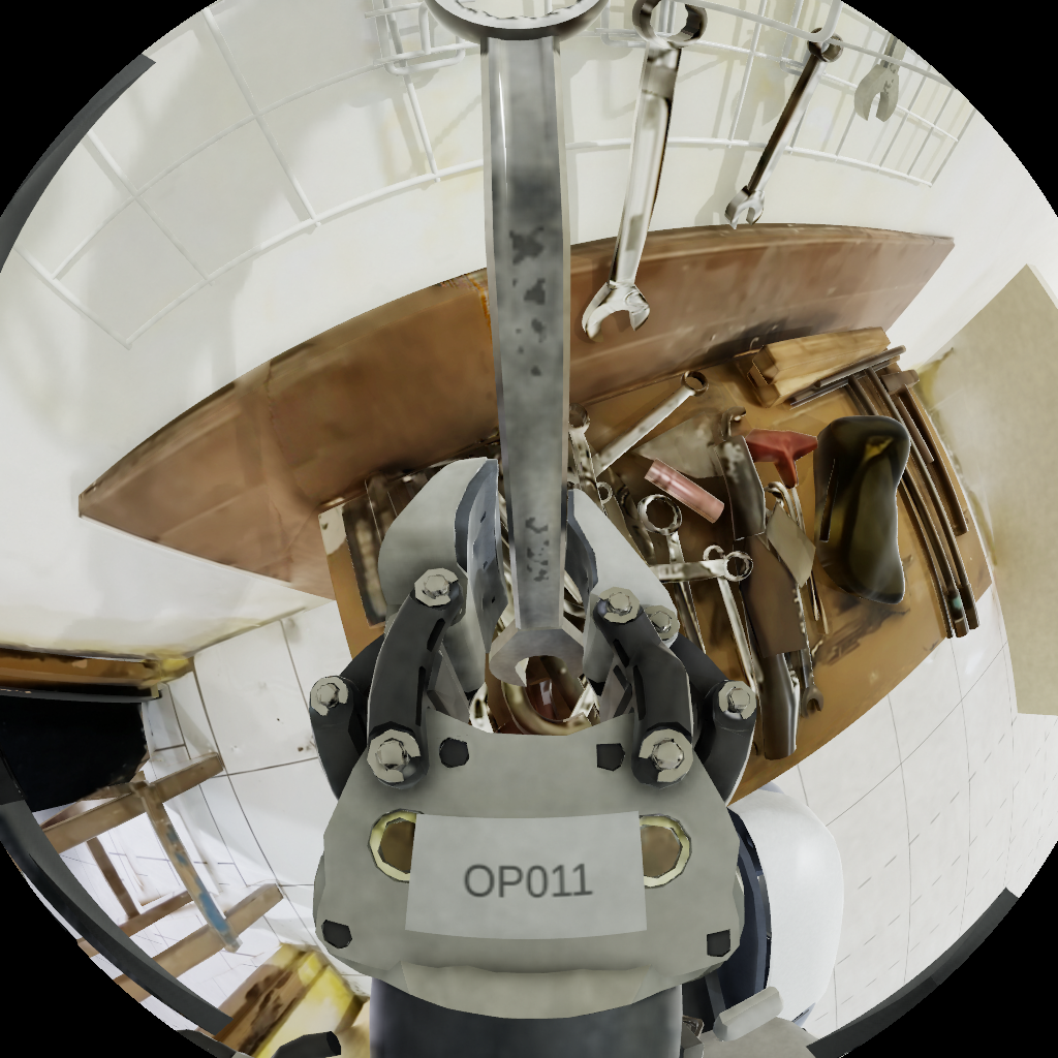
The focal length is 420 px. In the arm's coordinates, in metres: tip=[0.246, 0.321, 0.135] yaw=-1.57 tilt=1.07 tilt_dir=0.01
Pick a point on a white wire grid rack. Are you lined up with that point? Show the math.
White wire grid rack: at (114, 334)
Where the gripper would land if lowered straight down: (541, 570)
Error right in the image: about -0.209 m
Error up in the image: about 0.079 m
Image right, in the arm's axes = (cos(yaw), sin(yaw)) = (cos(-1.57), sin(-1.57)) = (0.001, -1.000)
Image up, in the arm's axes = (-sin(yaw), cos(yaw)) = (1.000, 0.001)
Move = error right * image right + error up * image up = -0.209 * (0.001, -1.000) + 0.079 * (1.000, 0.001) = (0.079, 0.209) m
Target = tip + move = (0.246, 0.321) + (0.079, 0.209) = (0.325, 0.530) m
Distance to move = sqrt(0.079^2 + 0.209^2) = 0.223 m
Lined up (within 0.02 m)? 0.223 >= 0.02, so no
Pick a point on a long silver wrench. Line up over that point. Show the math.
Long silver wrench: at (618, 292)
Where the gripper would land if lowered straight down: (541, 570)
Error right in the image: about 0.050 m
Error up in the image: about 0.158 m
Image right, in the arm's axes = (cos(yaw), sin(yaw)) = (cos(-1.57), sin(-1.57)) = (0.001, -1.000)
Image up, in the arm's axes = (-sin(yaw), cos(yaw)) = (1.000, 0.001)
Move = error right * image right + error up * image up = 0.050 * (0.001, -1.000) + 0.158 * (1.000, 0.001) = (0.158, -0.050) m
Target = tip + move = (0.246, 0.321) + (0.158, -0.050) = (0.404, 0.271) m
Distance to move = sqrt(0.158^2 + (-0.050)^2) = 0.166 m
Lined up to begin with (within 0.02 m)? 0.166 >= 0.02, so no
